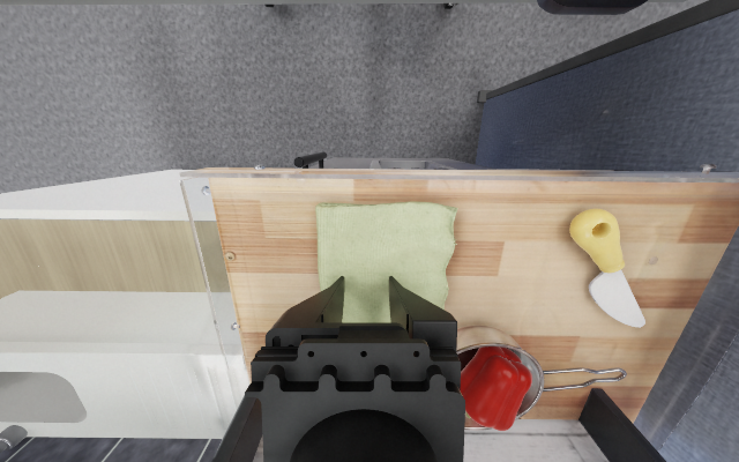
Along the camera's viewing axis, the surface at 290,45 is 65.5 cm out.
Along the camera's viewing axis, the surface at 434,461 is 8.6 cm out.
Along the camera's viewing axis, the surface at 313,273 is 20.3 cm out.
